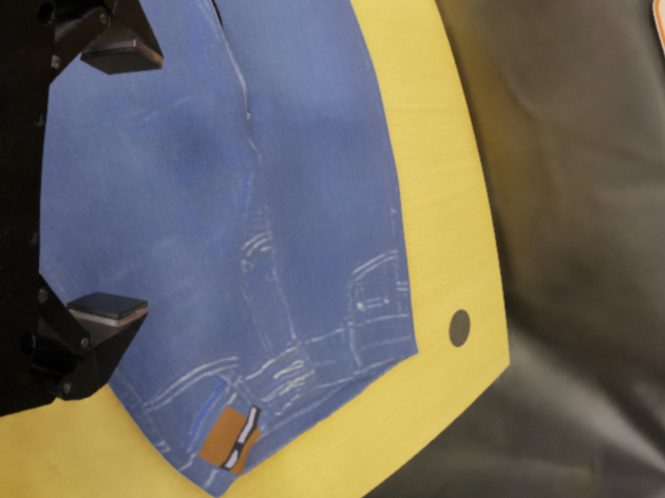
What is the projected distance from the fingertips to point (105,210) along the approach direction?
11.7 centimetres
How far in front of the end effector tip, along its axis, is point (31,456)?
3.8 centimetres
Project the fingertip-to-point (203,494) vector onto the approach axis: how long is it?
13.1 centimetres
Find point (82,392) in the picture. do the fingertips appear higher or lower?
higher
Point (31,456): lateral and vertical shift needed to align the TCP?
16.9 centimetres to the left / 21.2 centimetres down
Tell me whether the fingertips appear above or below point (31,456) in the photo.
above
